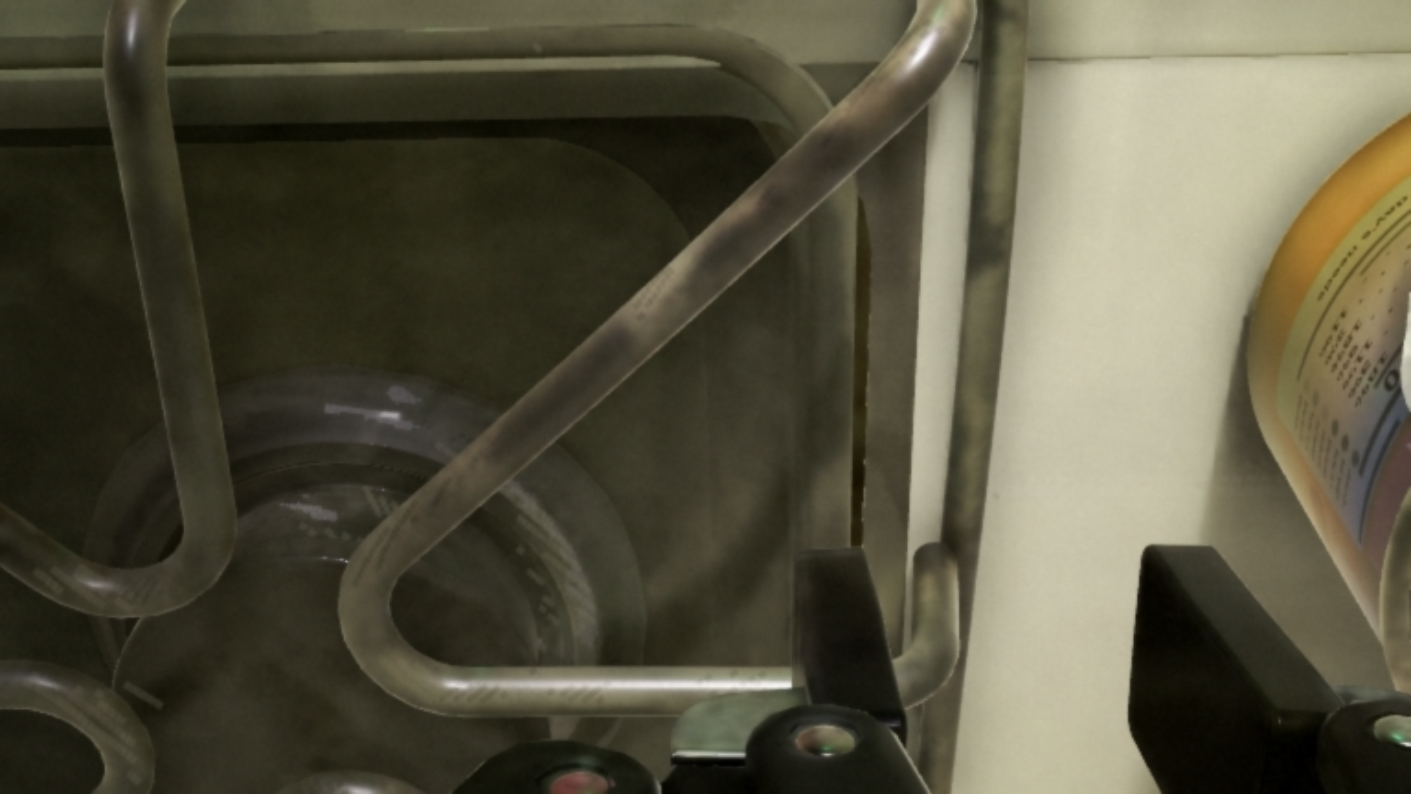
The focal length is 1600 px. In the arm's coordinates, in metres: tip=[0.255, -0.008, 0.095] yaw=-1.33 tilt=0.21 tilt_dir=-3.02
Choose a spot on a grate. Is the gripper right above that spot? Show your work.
Grate: pixel (849, 142)
Spot straight below the gripper: (905, 281)
Offset right in the picture: about -0.013 m
Offset up in the picture: about 0.037 m
Picture right, in the arm's axes = (cos(yaw), sin(yaw)) = (cos(-1.33), sin(-1.33)) = (0.238, -0.971)
Picture up, in the arm's axes = (-sin(yaw), cos(yaw)) = (0.971, 0.238)
Move = offset right * picture right + offset up * picture up = -0.013 * (0.238, -0.971) + 0.037 * (0.971, 0.238) = (0.033, 0.021) m
New position = tip + move = (0.255, -0.008) + (0.033, 0.021) = (0.288, 0.013) m
Length of the move = sqrt(0.033^2 + 0.021^2) = 0.039 m
Lined up (within 0.02 m)? 0.039 >= 0.02, so no
